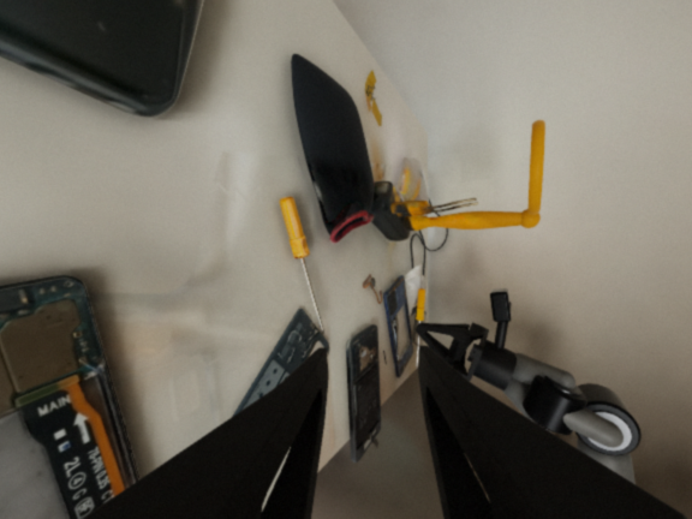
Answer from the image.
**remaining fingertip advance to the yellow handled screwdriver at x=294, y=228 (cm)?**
14.7 cm

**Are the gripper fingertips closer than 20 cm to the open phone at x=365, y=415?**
no

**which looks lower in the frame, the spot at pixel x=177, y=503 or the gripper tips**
the spot at pixel x=177, y=503

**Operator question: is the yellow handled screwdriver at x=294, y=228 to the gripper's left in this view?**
yes

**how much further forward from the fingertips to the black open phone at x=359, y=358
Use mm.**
190 mm

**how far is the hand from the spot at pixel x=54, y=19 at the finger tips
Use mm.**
183 mm

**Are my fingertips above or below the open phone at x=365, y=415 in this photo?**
above

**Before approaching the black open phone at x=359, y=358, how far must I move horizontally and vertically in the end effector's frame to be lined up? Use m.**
0.012 m left; 0.166 m down

